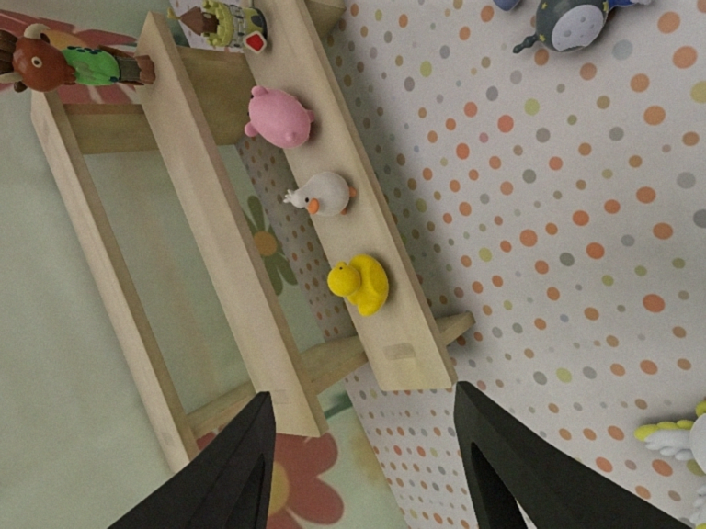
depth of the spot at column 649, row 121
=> approximately 18.4 cm
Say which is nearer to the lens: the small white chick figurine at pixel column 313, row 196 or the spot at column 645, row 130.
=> the spot at column 645, row 130
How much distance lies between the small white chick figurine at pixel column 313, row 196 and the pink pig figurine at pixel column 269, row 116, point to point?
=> approximately 5.8 cm
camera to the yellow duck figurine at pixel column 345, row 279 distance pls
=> approximately 23.4 cm
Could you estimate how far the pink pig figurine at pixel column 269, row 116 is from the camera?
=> approximately 24.2 cm
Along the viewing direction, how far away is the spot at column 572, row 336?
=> approximately 23.5 cm
